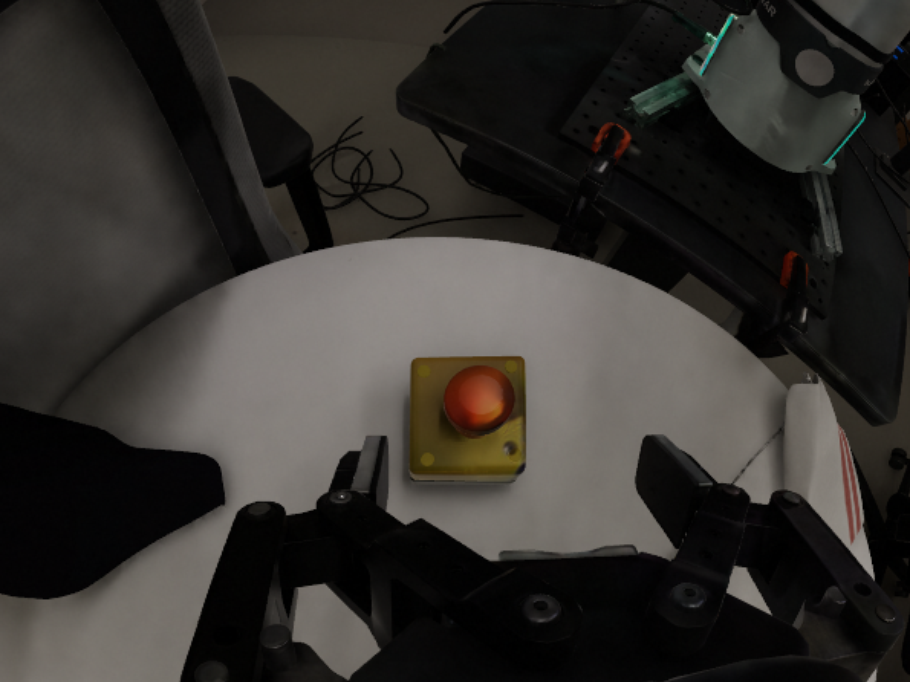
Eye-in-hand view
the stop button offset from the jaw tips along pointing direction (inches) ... 3.7
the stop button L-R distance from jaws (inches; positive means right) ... -0.6
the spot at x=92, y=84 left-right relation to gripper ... left
